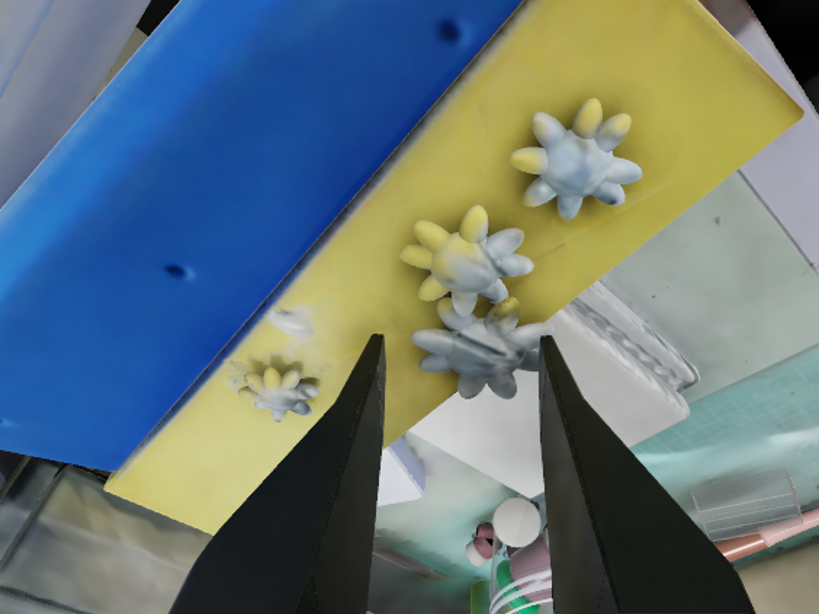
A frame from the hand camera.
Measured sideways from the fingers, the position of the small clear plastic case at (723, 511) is six inches to the right.
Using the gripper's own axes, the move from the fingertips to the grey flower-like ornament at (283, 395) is two inches to the left, zero inches down and zero inches forward.
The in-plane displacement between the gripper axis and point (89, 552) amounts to six inches to the left and five inches down.
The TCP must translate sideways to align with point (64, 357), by five inches to the left.
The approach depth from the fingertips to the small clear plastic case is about four inches.
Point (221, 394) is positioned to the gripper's left.
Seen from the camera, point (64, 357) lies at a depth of seven inches.
